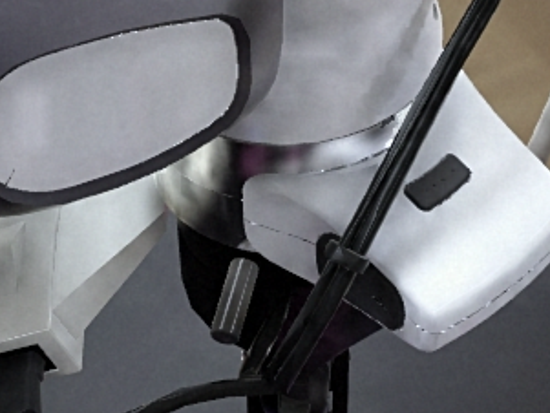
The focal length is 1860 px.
Of the pair the point at (79, 39) and the point at (373, 267), the one farther out is the point at (373, 267).
The point at (86, 357) lies at roughly ninety-one centimetres from the camera.
Measured from the camera, the point at (423, 21) is fifty-two centimetres away.
The image puts the point at (110, 324) at a depth of ninety-three centimetres.
Of the point at (150, 275) and the point at (59, 132), the one in front from the camera's view is the point at (59, 132).
The vector from the point at (59, 132) to the point at (150, 275) has a length of fifty centimetres.
